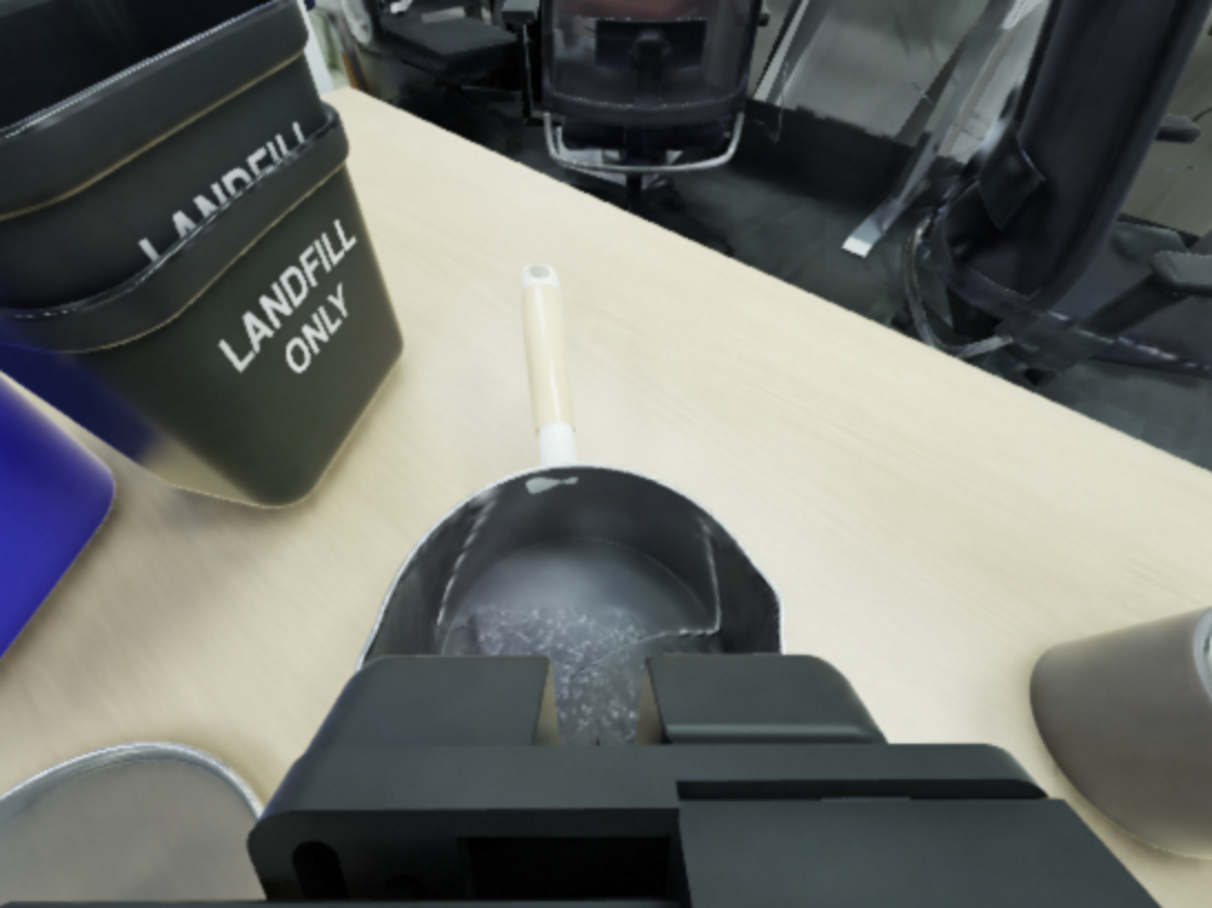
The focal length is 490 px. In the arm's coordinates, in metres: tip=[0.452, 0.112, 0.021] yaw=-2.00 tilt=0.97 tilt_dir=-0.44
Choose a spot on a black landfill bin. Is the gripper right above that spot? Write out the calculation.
Black landfill bin: at (21, 83)
Where the gripper would land: (591, 760)
Offset right in the image ≈ -0.259 m
Offset up in the image ≈ 0.254 m
Image right, in the arm's axes = (cos(yaw), sin(yaw)) = (cos(-2.00), sin(-2.00)) = (-0.416, -0.909)
Image up, in the arm's axes = (-sin(yaw), cos(yaw)) = (0.909, -0.416)
Move = offset right × image right + offset up × image up = -0.259 × (-0.416, -0.909) + 0.254 × (0.909, -0.416) = (0.339, 0.130) m
New position = tip + move = (0.452, 0.112) + (0.339, 0.130) = (0.791, 0.242) m
Length of the move = √(0.339² + 0.130²) = 0.363 m
Lined up (within 0.02 m)? 0.363 ≥ 0.02, so no
